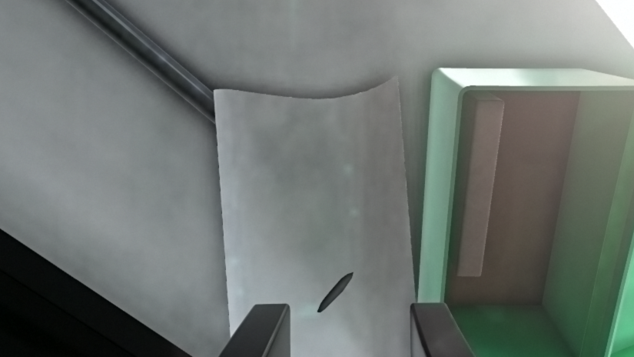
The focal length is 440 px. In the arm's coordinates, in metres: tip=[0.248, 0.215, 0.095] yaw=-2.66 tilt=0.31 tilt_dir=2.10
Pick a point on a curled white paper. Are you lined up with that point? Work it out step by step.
Curled white paper: at (320, 166)
Spot straight below the gripper: (355, 154)
Gap right in the image ≈ -0.018 m
Gap up in the image ≈ -0.006 m
Image right, in the arm's axes = (cos(yaw), sin(yaw)) = (cos(-2.66), sin(-2.66)) = (-0.886, -0.463)
Image up, in the arm's axes = (-sin(yaw), cos(yaw)) = (0.463, -0.886)
Move = gap right · image right + gap up · image up = -0.018 · (-0.886, -0.463) + (-0.006) · (0.463, -0.886) = (0.013, 0.014) m
Target = tip + move = (0.248, 0.215) + (0.013, 0.014) = (0.261, 0.229) m
Distance to move = √(0.013² + 0.014²) = 0.019 m
Lined up (within 0.02 m)? 0.019 < 0.02, so yes
